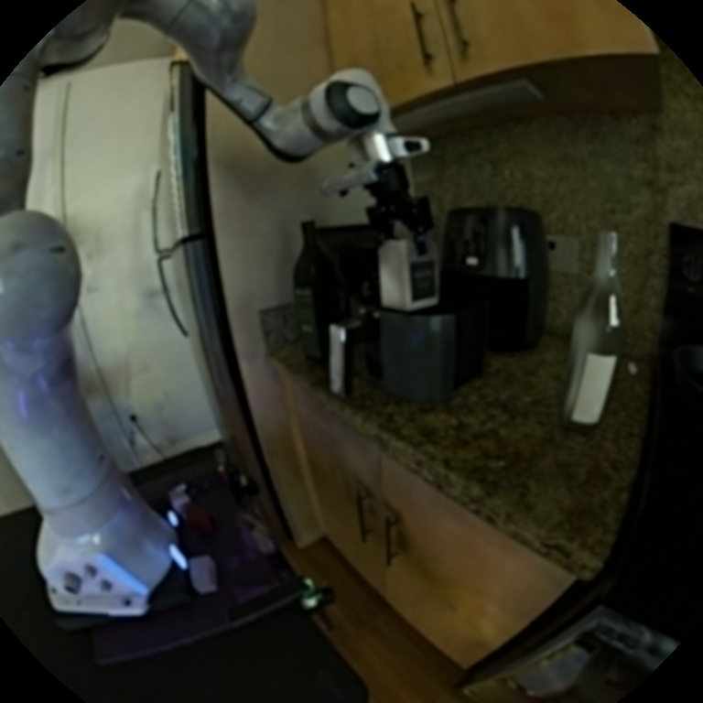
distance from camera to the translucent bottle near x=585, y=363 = 12.2 inches
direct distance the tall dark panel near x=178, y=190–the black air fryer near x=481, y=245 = 27.2 inches
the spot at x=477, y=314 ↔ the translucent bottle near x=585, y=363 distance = 8.2 inches
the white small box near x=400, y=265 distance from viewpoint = 19.7 inches
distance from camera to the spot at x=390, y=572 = 25.2 inches
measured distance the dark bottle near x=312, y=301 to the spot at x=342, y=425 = 9.9 inches
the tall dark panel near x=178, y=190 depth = 22.2 inches
